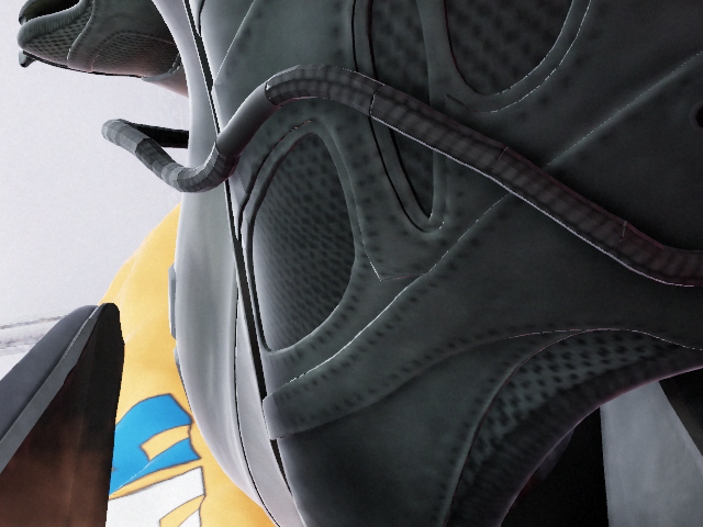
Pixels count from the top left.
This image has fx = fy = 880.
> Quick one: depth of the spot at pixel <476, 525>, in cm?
12.4 centimetres
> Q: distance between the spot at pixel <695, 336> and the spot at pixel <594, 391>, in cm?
1.5 centimetres
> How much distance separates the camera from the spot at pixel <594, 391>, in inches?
4.3 inches
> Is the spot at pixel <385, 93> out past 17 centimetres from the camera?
no
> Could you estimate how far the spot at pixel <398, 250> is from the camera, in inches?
4.3 inches
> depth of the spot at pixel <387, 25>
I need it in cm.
10.0 centimetres
